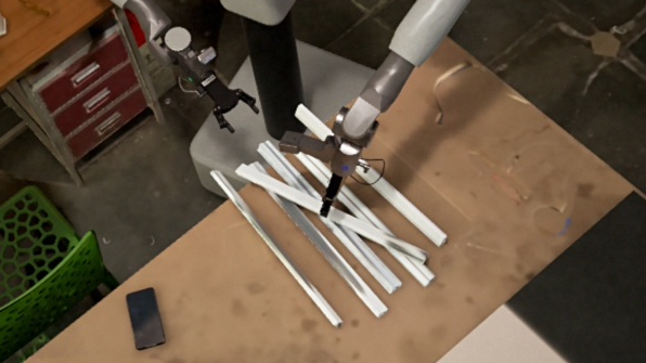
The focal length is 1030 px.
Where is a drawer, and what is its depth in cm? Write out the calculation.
Position in the image: (49, 95)
Edge pixels: (43, 102), (122, 43)
Size in the image = sqrt((122 - 43)^2 + (102 - 43)^2) = 99 px
True size: about 29.5 cm
Distance from the camera = focal length * true size / size in the image = 1030 * 29.5 / 99 = 306.9 cm
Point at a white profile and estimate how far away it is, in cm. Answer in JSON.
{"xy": [356, 225], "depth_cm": 234.4}
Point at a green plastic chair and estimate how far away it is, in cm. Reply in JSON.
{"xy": [23, 324], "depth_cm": 257.8}
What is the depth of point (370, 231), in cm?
233.4
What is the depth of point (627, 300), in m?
2.197
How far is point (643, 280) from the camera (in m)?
2.211
